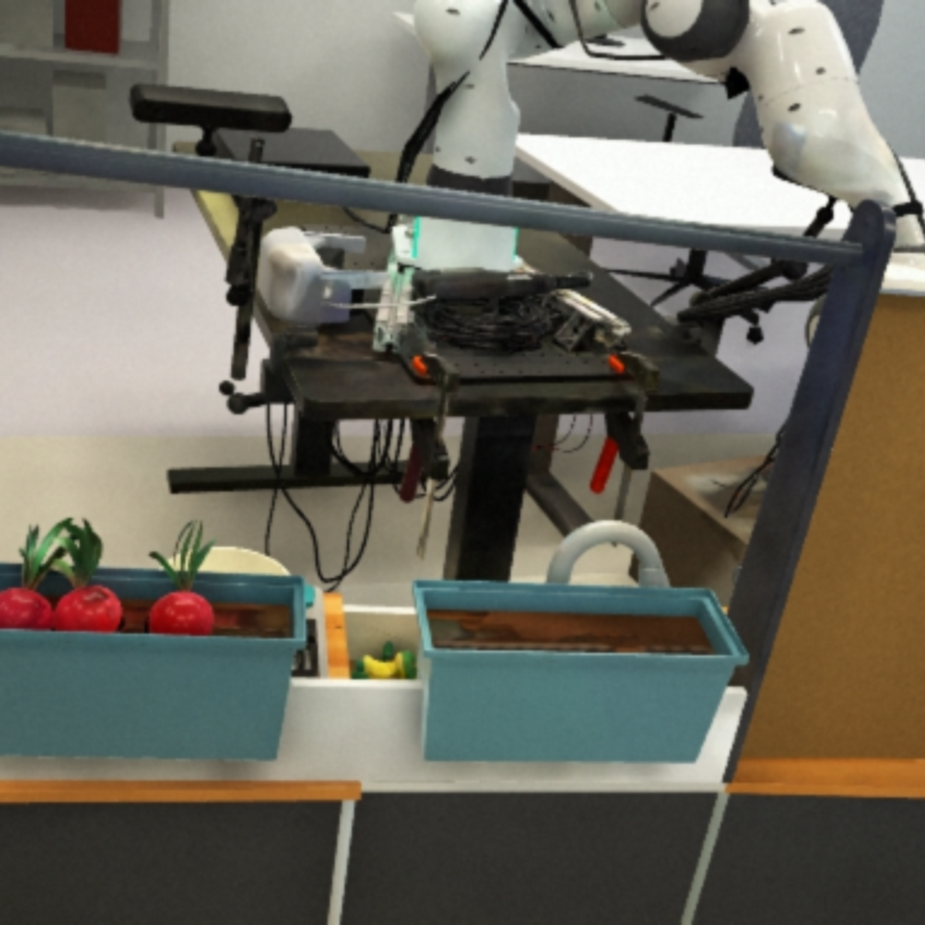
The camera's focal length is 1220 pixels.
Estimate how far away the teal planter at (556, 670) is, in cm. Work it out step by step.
Physical span ≈ 25.1 cm
Edge pixels: (416, 669), (731, 673)
Apparent span = √((731 - 416)² + (673 - 669)²) = 315 px
Distance from the camera = focal length · physical span / apparent span = 1220 · 25.1 / 315 = 97.2 cm
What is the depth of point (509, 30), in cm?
153.5
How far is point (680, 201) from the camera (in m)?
2.45
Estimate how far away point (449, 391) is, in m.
1.40
